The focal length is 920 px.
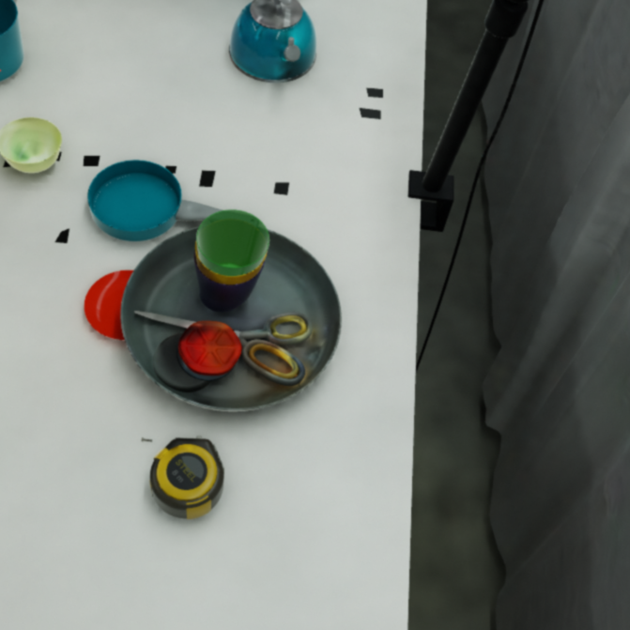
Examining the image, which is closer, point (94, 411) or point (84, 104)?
point (94, 411)

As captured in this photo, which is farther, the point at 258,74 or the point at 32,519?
the point at 258,74

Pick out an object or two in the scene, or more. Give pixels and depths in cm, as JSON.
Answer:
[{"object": "green cup", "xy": [225, 254], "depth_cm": 105.4}, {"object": "yellow handled utensil", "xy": [275, 342], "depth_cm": 104.3}, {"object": "tape measure", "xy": [195, 466], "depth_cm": 92.8}, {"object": "pale green bowl", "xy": [36, 145], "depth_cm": 118.5}, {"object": "teal frying pan", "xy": [146, 203], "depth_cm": 115.5}, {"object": "teal toy kettle", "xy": [256, 59], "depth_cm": 127.2}]

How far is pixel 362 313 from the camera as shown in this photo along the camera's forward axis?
3.605 feet

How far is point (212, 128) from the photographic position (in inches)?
48.80

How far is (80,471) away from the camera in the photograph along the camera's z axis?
3.132 feet

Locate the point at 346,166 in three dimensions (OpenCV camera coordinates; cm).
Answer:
(4.2, -19.7, 122.5)

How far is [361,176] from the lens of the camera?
1.217 metres

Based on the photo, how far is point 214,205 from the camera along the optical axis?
116.7 centimetres

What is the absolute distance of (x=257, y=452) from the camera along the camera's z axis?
98.7 centimetres

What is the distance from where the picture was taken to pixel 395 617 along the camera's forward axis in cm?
90.4

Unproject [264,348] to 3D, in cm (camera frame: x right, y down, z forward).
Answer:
(-5.7, 3.8, 103.5)

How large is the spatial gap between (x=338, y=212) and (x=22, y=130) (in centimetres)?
41.8

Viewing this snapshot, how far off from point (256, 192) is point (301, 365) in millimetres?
274

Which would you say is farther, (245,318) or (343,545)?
(245,318)

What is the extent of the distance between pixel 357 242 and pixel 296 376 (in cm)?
21.5

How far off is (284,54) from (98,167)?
11.46 inches

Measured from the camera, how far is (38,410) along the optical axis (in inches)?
38.90
